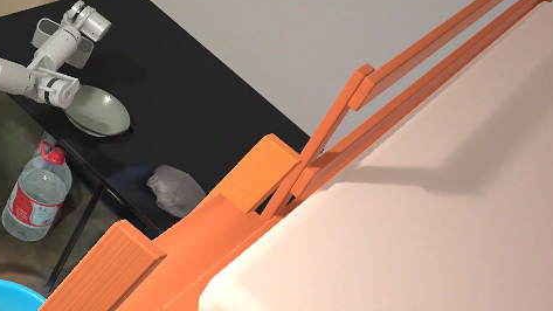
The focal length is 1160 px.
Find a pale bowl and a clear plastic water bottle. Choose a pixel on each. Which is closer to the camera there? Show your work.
Pale bowl: pixel (88, 117), depth ≈ 330.1 cm
Clear plastic water bottle: pixel (34, 204), depth ≈ 378.8 cm
Depths: 330.1 < 378.8
Answer: pale bowl
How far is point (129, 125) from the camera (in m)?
3.274
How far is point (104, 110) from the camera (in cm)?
333.5
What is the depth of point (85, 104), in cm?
332.4
